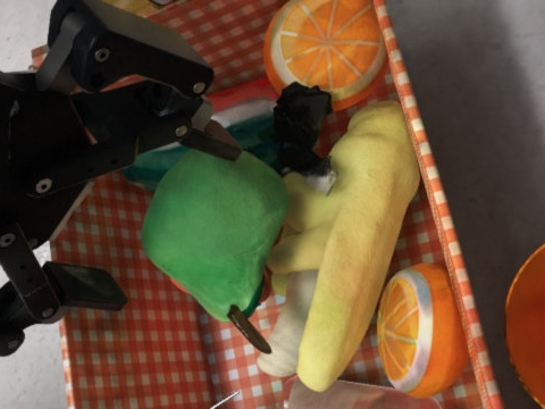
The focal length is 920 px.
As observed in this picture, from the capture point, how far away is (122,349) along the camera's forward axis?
1.416 ft

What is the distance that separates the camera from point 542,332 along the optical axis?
0.403m

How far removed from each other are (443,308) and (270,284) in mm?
108

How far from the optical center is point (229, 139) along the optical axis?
37.9cm

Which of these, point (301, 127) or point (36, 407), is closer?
point (301, 127)

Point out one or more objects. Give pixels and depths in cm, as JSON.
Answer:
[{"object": "orange toy food", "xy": [412, 334], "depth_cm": 38.2}, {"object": "plush banana", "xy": [337, 292], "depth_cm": 39.7}, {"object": "green toy", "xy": [200, 224], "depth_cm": 39.5}]

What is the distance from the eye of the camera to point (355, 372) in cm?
45.3

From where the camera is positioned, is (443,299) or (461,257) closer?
(461,257)

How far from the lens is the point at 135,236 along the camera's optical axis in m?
0.469

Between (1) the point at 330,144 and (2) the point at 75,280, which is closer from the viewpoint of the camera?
(2) the point at 75,280

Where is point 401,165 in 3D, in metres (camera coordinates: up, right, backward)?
(0.018, 0.059, -0.423)

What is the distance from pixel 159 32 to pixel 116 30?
0.109 feet

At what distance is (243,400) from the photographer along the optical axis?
47.0 centimetres

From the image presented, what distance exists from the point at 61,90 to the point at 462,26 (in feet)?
0.803

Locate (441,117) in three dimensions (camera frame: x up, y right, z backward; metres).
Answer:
(0.044, 0.085, -0.470)

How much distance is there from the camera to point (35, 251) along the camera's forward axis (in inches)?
21.38

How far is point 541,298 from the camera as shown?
394 millimetres

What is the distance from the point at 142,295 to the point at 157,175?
6.0 cm
